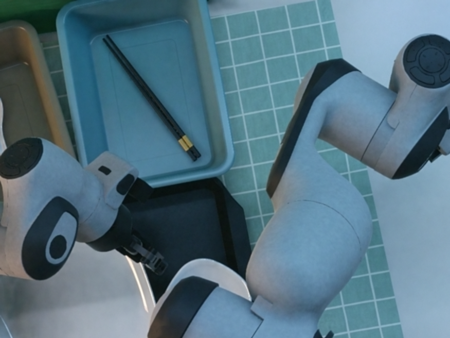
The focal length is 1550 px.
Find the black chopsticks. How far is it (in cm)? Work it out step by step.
Pixel: (175, 123)
Opposite edges: (106, 35), (199, 157)
Size in the image = √((199 - 106)² + (157 - 35)²) = 153 px
Real size ≈ 24.2 cm
Depth = focal length · real size / size in the image = 1550 · 24.2 / 153 = 245.2 cm
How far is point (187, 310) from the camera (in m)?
1.64
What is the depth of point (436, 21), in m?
2.41
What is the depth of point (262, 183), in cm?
237.9
